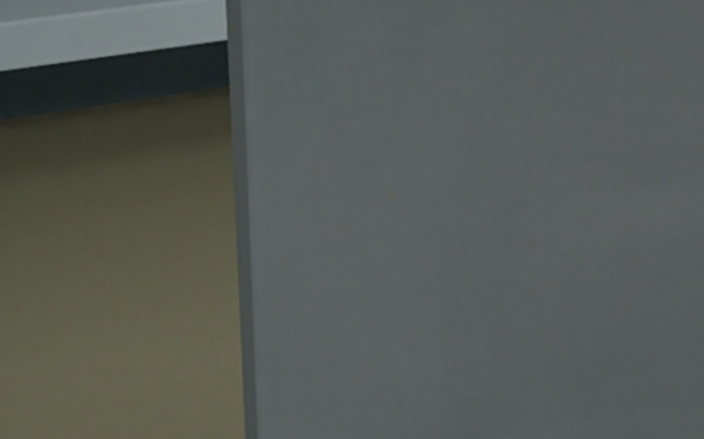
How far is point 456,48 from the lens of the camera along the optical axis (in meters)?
0.229

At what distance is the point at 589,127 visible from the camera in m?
0.242

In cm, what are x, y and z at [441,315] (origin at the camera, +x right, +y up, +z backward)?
(1.5, -1.6, -25.3)

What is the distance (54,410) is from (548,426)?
5.599ft

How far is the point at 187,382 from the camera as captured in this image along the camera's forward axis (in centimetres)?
196.7

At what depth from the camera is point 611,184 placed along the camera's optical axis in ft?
0.817

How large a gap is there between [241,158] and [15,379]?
1.802 meters

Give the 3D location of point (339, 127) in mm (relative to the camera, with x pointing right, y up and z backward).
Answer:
(-2, 14, -230)

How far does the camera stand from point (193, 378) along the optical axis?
1975 millimetres

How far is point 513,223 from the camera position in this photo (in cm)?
24.8

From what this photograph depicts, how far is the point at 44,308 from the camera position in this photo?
2113 mm

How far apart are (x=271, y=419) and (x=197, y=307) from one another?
187.4cm

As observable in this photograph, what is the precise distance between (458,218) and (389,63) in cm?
3.1

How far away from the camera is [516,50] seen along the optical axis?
9.12 inches

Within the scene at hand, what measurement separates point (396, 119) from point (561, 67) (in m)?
0.027

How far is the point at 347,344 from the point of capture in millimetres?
251

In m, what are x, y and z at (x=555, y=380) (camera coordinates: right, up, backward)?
(0.036, -0.029, -0.267)
